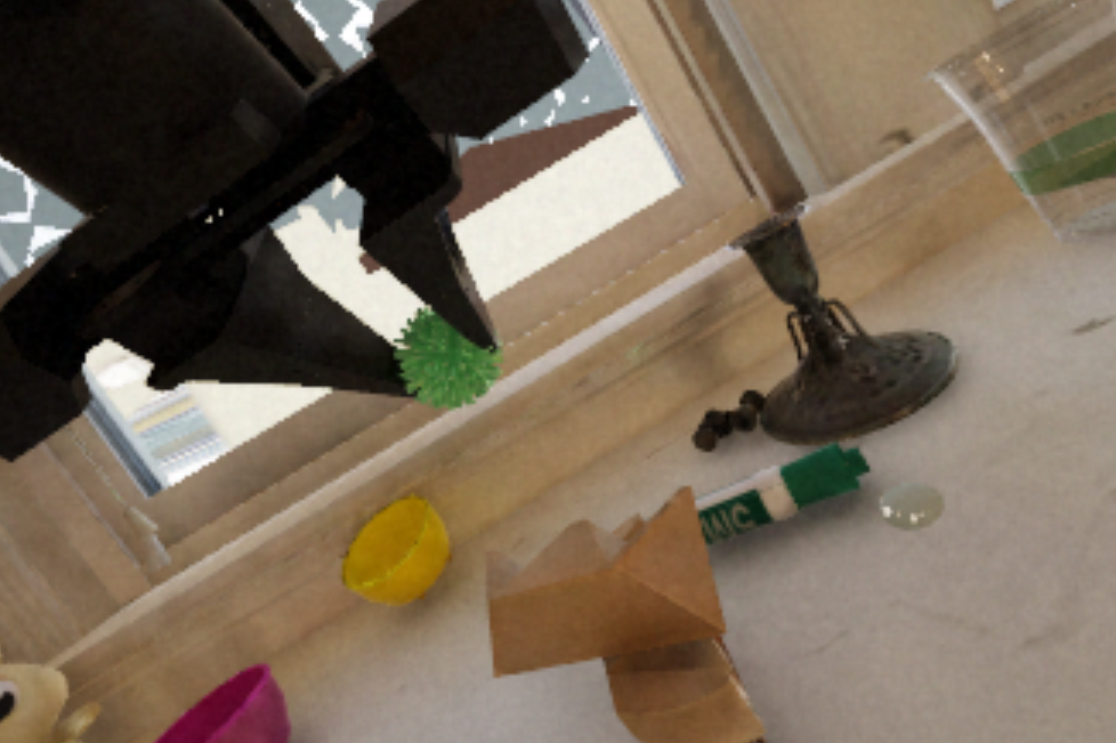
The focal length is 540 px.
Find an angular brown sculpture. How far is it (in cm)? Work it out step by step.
Position in the image: (549, 628)
Edge pixels: (486, 602), (708, 560)
Apparent size = √((708 - 486)² + (602 - 560)²) = 226 px
Real size ≈ 5.1 cm
Distance = focal length · real size / apparent size = 540 · 5.1 / 226 = 12.2 cm
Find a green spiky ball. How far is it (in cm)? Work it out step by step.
Position in the image: (436, 347)
Edge pixels: (394, 339), (489, 386)
Apparent size = √((489 - 394)² + (386 - 339)²) = 106 px
Real size ≈ 3.8 cm
Distance = focal length · real size / apparent size = 540 · 3.8 / 106 = 19.4 cm
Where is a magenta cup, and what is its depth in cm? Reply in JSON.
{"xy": [241, 720], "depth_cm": 21.9}
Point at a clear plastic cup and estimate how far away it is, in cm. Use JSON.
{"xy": [1083, 49], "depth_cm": 22.7}
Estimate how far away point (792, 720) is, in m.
0.131
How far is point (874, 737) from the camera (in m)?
0.118
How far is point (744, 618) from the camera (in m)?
0.168
